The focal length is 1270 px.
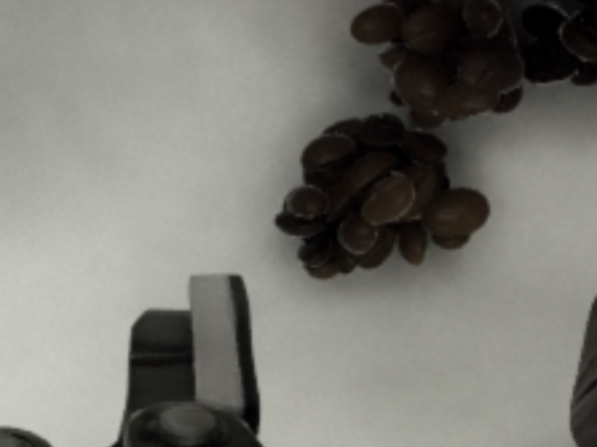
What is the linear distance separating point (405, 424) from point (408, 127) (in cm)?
6.6

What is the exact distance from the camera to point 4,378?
0.260 metres

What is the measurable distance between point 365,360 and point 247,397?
138 mm

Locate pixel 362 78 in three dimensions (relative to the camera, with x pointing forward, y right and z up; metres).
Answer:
(0.243, 0.012, 0.027)

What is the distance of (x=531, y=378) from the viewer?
0.272 metres

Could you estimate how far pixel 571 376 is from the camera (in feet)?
0.894

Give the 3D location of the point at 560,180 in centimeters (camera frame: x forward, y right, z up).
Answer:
(25.5, 5.0, 0.8)

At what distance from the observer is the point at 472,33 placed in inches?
8.79

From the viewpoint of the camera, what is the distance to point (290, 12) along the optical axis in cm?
23.7

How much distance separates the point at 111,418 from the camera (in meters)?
0.266

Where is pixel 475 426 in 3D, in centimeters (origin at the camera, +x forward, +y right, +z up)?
(27.5, 3.7, -4.3)

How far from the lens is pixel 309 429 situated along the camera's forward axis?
271mm

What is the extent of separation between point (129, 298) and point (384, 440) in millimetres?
64

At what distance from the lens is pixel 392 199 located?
0.748 feet

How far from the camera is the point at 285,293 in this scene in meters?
0.259

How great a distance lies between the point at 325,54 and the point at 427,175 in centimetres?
2.9
